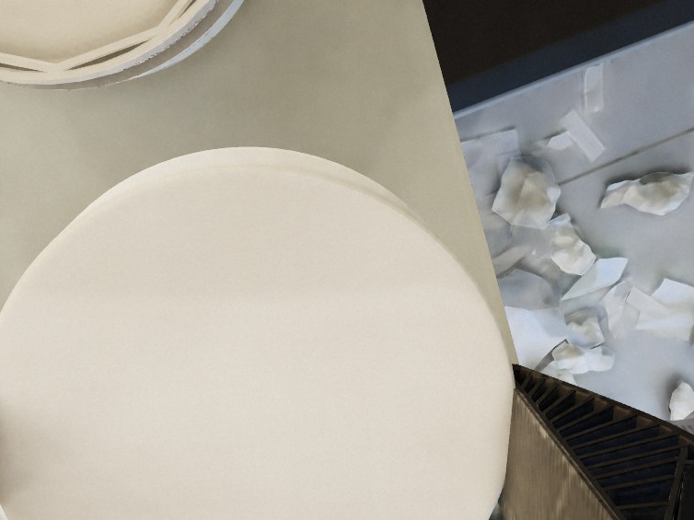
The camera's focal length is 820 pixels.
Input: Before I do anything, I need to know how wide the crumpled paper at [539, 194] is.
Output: 2.7 inches.
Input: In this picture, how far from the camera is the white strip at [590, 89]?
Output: 38.7 inches.
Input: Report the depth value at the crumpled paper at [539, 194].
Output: 38.4 inches.
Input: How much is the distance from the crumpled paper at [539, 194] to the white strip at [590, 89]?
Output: 5.6 inches.
